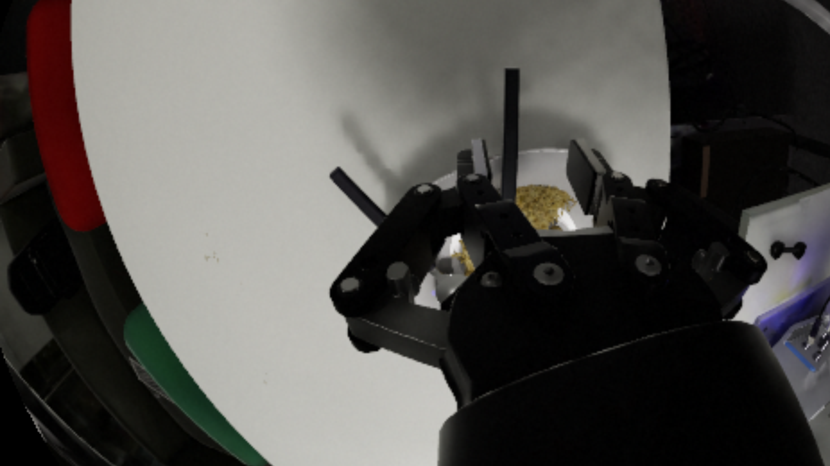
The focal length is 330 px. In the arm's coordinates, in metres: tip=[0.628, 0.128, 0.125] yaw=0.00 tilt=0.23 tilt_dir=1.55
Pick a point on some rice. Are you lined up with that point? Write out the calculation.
Rice: at (556, 201)
Going straight down, the gripper lands at: (512, 136)
Offset right in the image ≈ 0.044 m
Offset up in the image ≈ -0.062 m
Image right, in the arm's axes = (cos(yaw), sin(yaw)) = (cos(0.00), sin(0.00)) = (1.000, 0.000)
Image up, in the arm's axes = (-sin(yaw), cos(yaw)) = (0.000, 1.000)
Move = offset right × image right + offset up × image up = 0.044 × (1.000, 0.000) + (-0.062) × (0.000, 1.000) = (0.044, -0.062) m
New position = tip + move = (0.628, 0.128) + (0.044, -0.062) = (0.672, 0.066) m
Distance to move = √(0.044² + (-0.062)²) = 0.076 m
Lined up (within 0.02 m)? 0.076 ≥ 0.02, so no
